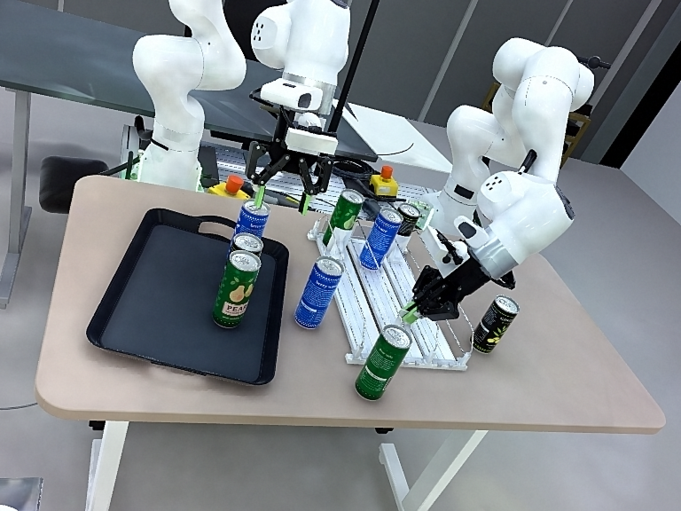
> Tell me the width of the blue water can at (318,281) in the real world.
Approx. 0.050 metres.
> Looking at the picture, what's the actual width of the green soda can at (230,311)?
Approx. 0.051 metres.
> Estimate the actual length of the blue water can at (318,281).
Approx. 0.137 metres.
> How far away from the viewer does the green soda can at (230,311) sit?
Approx. 0.990 metres.
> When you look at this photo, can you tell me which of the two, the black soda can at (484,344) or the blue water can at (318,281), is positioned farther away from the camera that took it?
The black soda can.
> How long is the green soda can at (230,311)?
Approx. 0.136 metres.
